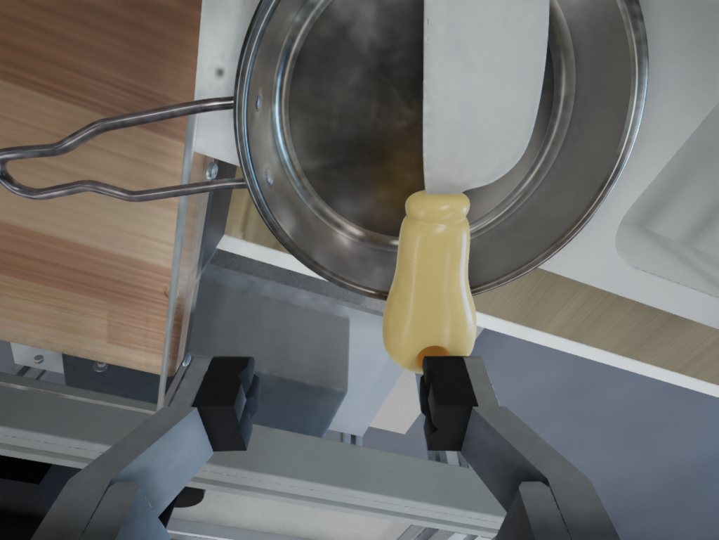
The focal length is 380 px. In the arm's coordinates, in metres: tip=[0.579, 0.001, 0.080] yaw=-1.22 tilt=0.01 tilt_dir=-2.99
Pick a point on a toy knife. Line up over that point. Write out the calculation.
Toy knife: pixel (479, 140)
Where the gripper would land: (350, 178)
Offset right in the picture ≈ 0.032 m
Offset up in the picture ≈ 0.059 m
Picture right, in the arm's axes = (cos(yaw), sin(yaw)) = (cos(-1.22), sin(-1.22)) = (0.344, -0.939)
Picture up, in the arm's axes = (-sin(yaw), cos(yaw)) = (0.939, 0.344)
Move = offset right · picture right + offset up · picture up = 0.032 · (0.344, -0.939) + 0.059 · (0.939, 0.344) = (0.066, -0.010) m
Goal = tip + move = (0.579, 0.001) + (0.066, -0.010) = (0.645, -0.009) m
Distance to move = √(0.066² + (-0.010)²) = 0.067 m
Lined up to begin with (within 0.02 m)? 0.067 ≥ 0.02, so no
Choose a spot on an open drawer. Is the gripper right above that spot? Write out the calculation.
Open drawer: pixel (588, 350)
Where the gripper would land: (350, 178)
Offset right in the picture ≈ 0.192 m
Offset up in the picture ≈ -0.144 m
Picture right, in the arm's axes = (cos(yaw), sin(yaw)) = (cos(-1.22), sin(-1.22)) = (0.344, -0.939)
Picture up, in the arm's axes = (-sin(yaw), cos(yaw)) = (0.939, 0.344)
Move = offset right · picture right + offset up · picture up = 0.192 · (0.344, -0.939) + (-0.144) · (0.939, 0.344) = (-0.069, -0.230) m
Goal = tip + move = (0.579, 0.001) + (-0.069, -0.230) = (0.510, -0.229) m
Distance to move = √((-0.069)² + (-0.230)²) = 0.240 m
Lined up (within 0.02 m)? 0.240 ≥ 0.02, so no
